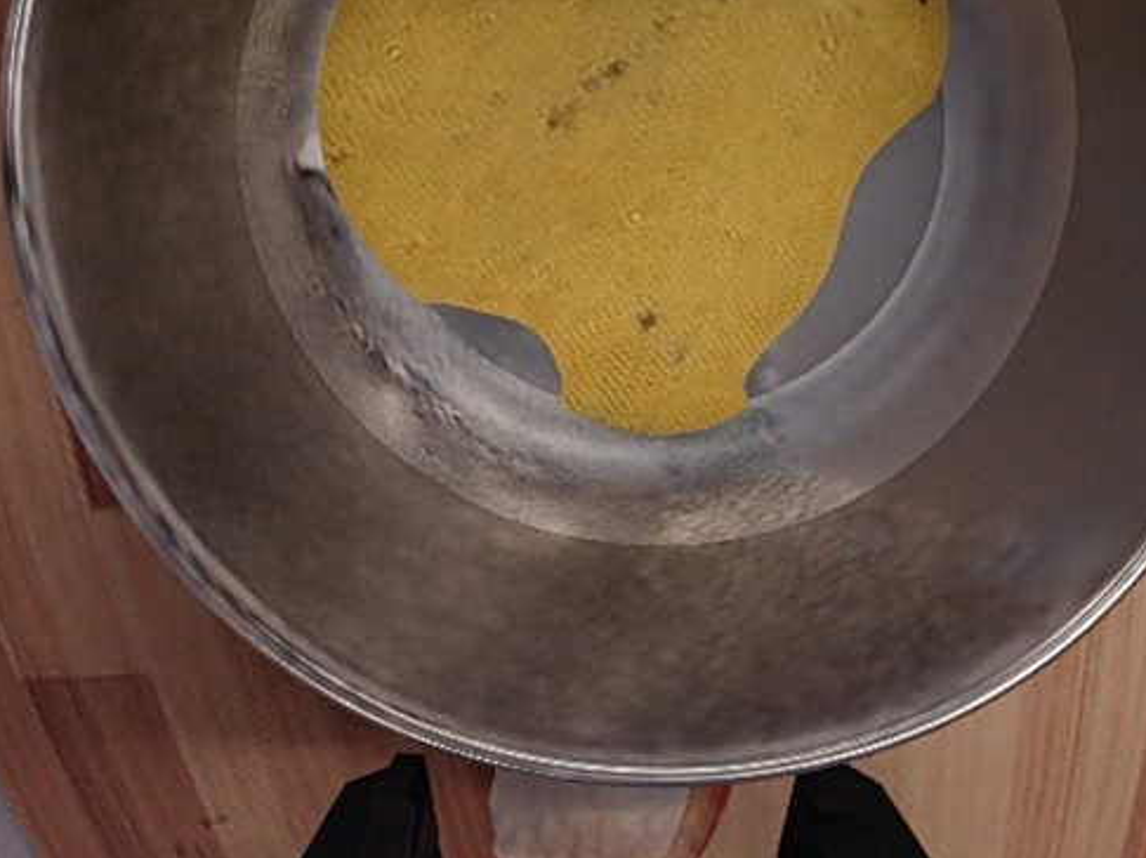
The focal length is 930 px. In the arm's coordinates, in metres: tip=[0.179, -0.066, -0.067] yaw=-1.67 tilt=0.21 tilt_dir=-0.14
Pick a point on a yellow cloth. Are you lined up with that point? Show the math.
Yellow cloth: pixel (609, 192)
Spot straight below the gripper: (609, 713)
Gap right in the image ≈ -0.001 m
Gap up in the image ≈ 0.080 m
Image right, in the arm's axes = (cos(yaw), sin(yaw)) = (cos(-1.67), sin(-1.67)) = (-0.099, -0.995)
Image up, in the arm's axes = (-sin(yaw), cos(yaw)) = (0.995, -0.099)
Move = gap right × image right + gap up × image up = -0.001 × (-0.099, -0.995) + 0.080 × (0.995, -0.099) = (0.080, -0.007) m
New position = tip + move = (0.179, -0.066) + (0.080, -0.007) = (0.259, -0.073) m
Length of the move = √(0.080² + (-0.007)²) = 0.080 m
Lined up (within 0.02 m)? 0.080 ≥ 0.02, so no
